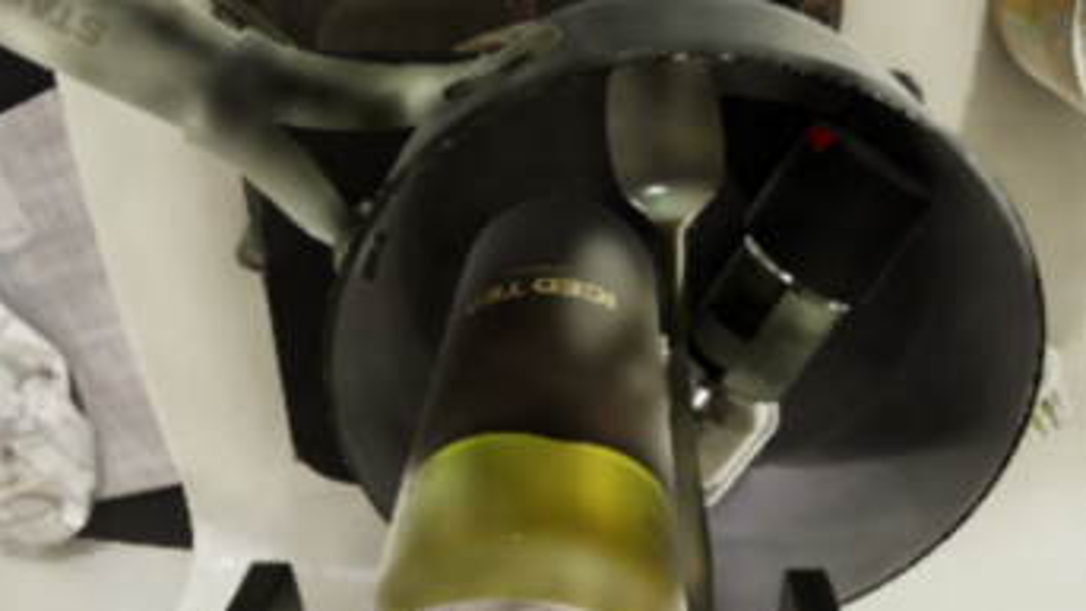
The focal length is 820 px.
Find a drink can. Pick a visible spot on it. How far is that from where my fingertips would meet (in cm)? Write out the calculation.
Where the fingertips would meet: at (536, 569), depth ~ 14.9 cm
Drink can: at (536, 362), depth ~ 16.1 cm
Ahead = object depth - fingertip depth = 16.1 - 14.9 = 1.2 cm
Right of the fingertips ~ -0.1 cm
Down from the fingertips ~ -3.9 cm
Straight-line distance = sqrt(ahead**2 + right**2 + down**2) = sqrt(1.2**2 + (-0.1)**2 + (-3.9)**2) = 4.1 cm
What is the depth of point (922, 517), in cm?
20.8
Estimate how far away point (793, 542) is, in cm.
23.8
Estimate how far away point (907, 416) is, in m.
0.234
